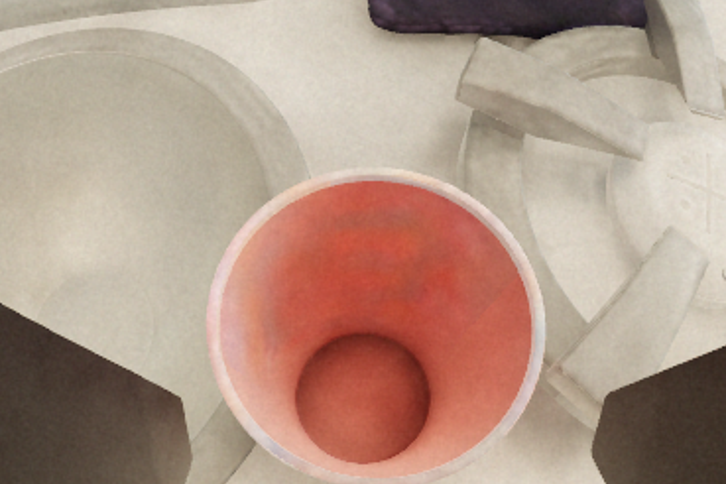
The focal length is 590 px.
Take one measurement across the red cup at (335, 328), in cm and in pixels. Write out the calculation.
True size ≈ 4.3 cm
Edge pixels: (206, 328), (544, 328)
Size in pixels = 544 − 206 = 338 px
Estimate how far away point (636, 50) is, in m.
0.151
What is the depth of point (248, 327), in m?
0.085
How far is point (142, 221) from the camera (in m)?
0.193
